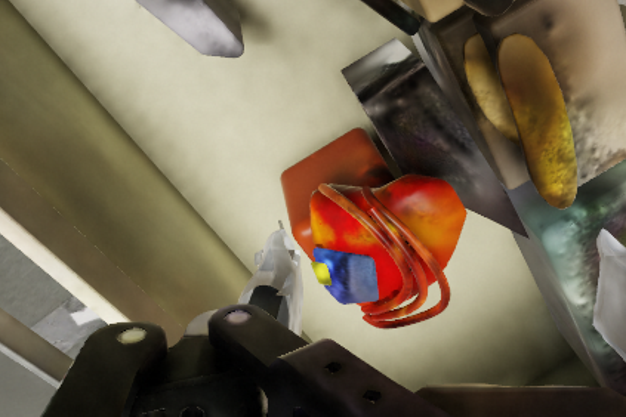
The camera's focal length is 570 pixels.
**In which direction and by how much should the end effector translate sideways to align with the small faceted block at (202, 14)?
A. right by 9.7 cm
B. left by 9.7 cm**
B. left by 9.7 cm

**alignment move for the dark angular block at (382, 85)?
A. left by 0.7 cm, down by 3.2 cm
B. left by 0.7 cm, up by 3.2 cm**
B. left by 0.7 cm, up by 3.2 cm

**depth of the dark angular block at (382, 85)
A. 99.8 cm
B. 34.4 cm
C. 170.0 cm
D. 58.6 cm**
B. 34.4 cm

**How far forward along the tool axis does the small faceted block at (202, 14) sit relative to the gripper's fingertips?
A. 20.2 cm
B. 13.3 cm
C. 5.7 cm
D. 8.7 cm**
B. 13.3 cm

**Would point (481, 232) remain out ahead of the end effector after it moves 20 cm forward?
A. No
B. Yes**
B. Yes

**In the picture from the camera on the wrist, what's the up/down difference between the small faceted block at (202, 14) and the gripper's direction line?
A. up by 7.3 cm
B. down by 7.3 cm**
A. up by 7.3 cm

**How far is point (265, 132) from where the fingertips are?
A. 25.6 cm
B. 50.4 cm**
A. 25.6 cm

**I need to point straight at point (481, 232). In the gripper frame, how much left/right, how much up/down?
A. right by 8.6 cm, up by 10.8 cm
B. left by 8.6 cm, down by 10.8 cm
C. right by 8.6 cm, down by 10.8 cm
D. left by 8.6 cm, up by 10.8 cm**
C. right by 8.6 cm, down by 10.8 cm

